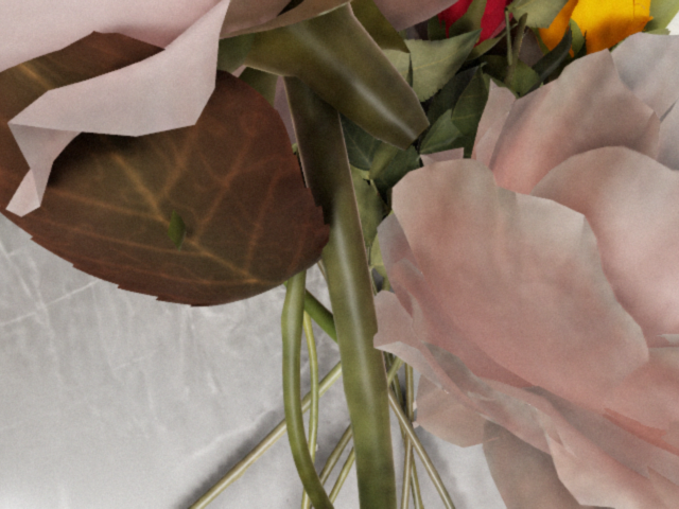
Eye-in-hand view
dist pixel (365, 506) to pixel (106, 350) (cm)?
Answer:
Roughly 22.8 centimetres.
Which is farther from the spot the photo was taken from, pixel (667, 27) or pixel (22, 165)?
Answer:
It would be pixel (667, 27).
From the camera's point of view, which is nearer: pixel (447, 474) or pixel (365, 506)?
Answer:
It's pixel (365, 506).
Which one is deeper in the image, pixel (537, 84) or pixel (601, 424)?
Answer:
Pixel (537, 84), it's more distant.
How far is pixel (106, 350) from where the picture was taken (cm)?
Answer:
It's about 27.5 centimetres away.
